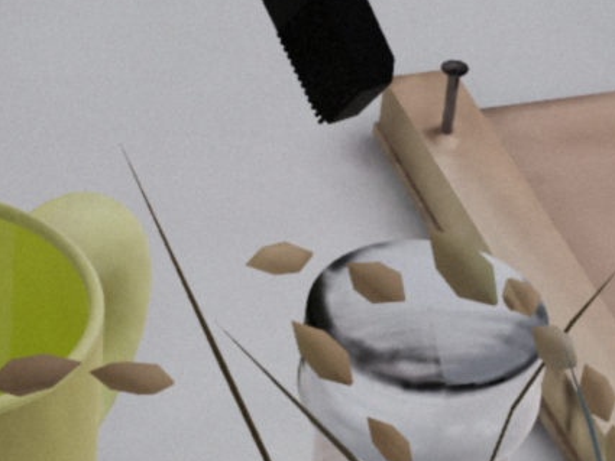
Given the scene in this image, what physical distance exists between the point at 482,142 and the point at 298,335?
0.610m

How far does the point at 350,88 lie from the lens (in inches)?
23.18

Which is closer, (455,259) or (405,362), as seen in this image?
(455,259)

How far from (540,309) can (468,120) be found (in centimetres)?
35.2

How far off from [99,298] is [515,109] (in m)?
0.260

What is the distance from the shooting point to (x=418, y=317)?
591mm

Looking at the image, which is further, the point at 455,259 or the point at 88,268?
the point at 88,268

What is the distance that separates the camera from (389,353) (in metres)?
0.583

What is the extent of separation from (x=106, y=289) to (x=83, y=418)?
0.074m

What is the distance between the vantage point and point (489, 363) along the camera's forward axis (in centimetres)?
58.3

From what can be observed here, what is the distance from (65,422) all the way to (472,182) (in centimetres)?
21.7

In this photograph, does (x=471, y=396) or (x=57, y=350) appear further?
(x=57, y=350)

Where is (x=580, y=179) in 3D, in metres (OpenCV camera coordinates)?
(0.073, -0.014, 0.953)

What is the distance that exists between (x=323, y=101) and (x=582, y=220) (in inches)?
13.70

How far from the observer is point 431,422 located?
0.581 meters

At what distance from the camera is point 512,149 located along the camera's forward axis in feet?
3.156

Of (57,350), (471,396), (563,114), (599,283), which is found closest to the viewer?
(471,396)

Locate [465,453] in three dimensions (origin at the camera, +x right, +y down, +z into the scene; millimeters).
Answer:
(26, 37, 587)

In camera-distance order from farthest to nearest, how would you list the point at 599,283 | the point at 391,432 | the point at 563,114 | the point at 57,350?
the point at 563,114 → the point at 599,283 → the point at 57,350 → the point at 391,432

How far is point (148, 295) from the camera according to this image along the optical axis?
2.685 ft

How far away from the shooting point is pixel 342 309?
1.939 feet

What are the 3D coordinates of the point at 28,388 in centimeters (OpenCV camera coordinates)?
(-1.6, 0.9, 20.7)

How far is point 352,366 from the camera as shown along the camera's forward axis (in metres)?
0.580
